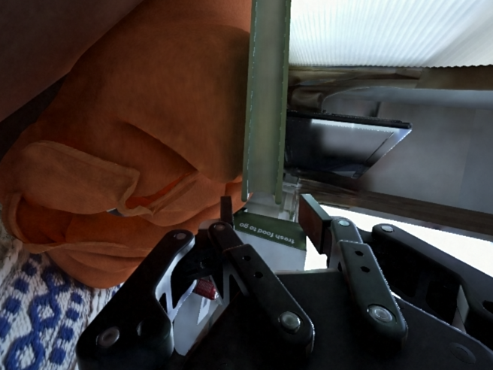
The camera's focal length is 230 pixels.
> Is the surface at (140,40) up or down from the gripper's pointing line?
up
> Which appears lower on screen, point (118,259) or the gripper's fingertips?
point (118,259)
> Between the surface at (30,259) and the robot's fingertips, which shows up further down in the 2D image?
the surface at (30,259)
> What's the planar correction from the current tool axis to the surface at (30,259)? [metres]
left: 0.250, down: 0.108
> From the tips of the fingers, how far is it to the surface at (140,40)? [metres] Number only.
0.149
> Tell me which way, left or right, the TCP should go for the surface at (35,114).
left
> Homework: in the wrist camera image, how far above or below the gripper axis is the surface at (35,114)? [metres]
up: 0.047
